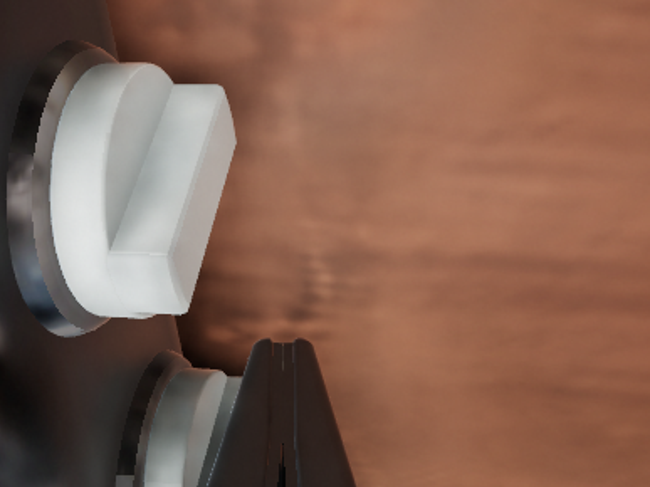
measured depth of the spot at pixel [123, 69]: 8 centimeters.
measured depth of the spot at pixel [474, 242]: 11 centimeters.
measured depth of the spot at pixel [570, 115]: 9 centimeters.
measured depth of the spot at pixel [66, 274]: 8 centimeters.
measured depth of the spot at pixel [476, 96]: 9 centimeters.
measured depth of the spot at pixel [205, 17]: 9 centimeters.
